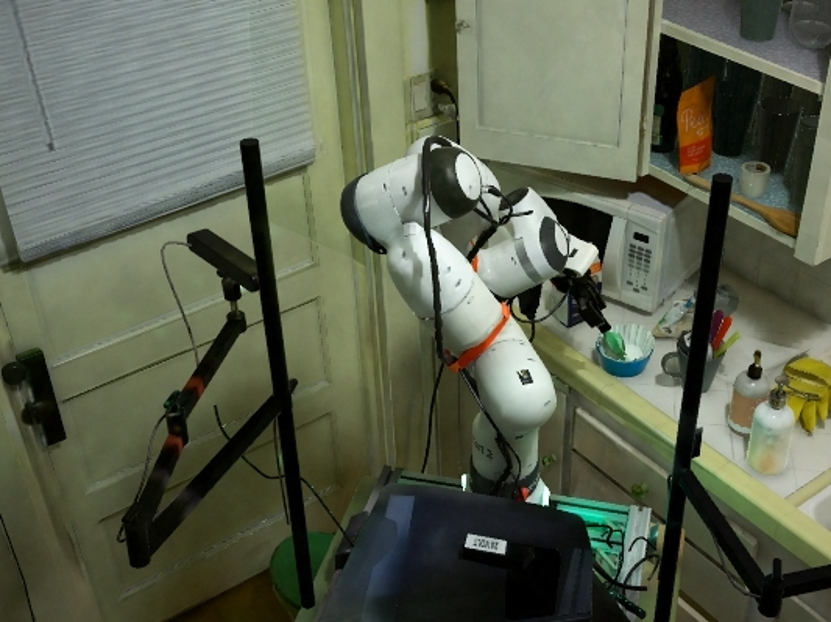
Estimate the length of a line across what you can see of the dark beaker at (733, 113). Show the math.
Real span ~ 15.8 cm
Endpoints: (730, 157), (736, 81)
Span in pixels = sqrt((736 - 730)**2 + (157 - 81)**2) = 76 px
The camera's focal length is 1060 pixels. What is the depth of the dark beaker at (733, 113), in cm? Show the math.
Depth = focal length * real span / span in pixels = 1060 * 15.8 / 76 = 220.4 cm
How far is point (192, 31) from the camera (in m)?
2.074
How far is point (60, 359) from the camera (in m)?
2.281
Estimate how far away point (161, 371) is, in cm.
246.0
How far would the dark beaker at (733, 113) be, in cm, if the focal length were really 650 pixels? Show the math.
Depth = focal length * real span / span in pixels = 650 * 15.8 / 76 = 135.1 cm
